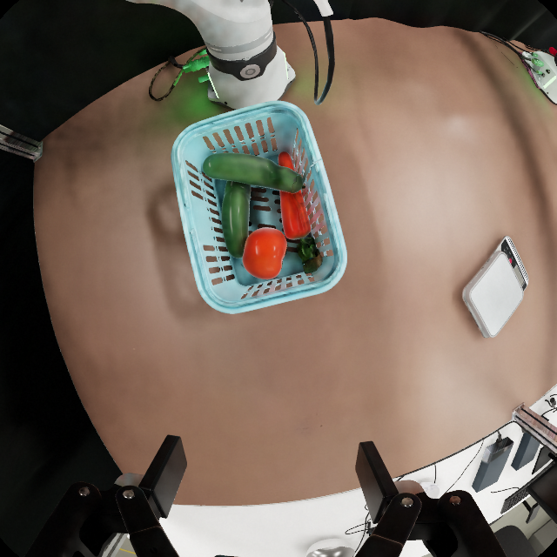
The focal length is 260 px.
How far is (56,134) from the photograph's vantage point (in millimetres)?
479

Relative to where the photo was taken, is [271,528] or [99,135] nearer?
[99,135]

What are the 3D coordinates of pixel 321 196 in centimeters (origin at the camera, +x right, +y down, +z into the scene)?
(5.6, -10.7, 32.6)

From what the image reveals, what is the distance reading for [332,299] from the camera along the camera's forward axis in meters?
0.476

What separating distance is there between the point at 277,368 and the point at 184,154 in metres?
0.411

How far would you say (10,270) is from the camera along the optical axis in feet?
1.313

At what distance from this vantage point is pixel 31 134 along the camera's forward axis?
43.3 cm

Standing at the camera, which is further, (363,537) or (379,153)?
(363,537)

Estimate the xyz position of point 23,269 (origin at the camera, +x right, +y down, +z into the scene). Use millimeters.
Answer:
(-654, -23, 447)

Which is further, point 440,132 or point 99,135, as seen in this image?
point 99,135

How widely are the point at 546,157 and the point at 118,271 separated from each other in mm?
1183

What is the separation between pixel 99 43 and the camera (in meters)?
0.307

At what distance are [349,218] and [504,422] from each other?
2.447 feet

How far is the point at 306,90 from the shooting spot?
0.447 m

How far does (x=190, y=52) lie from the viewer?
448 mm

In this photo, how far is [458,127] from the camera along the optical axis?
0.432 metres

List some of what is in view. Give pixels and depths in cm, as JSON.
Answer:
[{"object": "red pepper", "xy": [292, 222], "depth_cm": 42.1}, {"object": "green cucumber", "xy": [264, 173], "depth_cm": 39.0}, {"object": "power supply", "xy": [489, 465], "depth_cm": 45.0}, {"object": "digital scale", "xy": [494, 285], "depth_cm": 41.8}, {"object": "red tomato", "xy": [265, 253], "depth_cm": 38.3}, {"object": "blue shopping basket", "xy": [225, 297], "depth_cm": 35.7}]

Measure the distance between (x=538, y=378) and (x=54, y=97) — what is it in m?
1.532
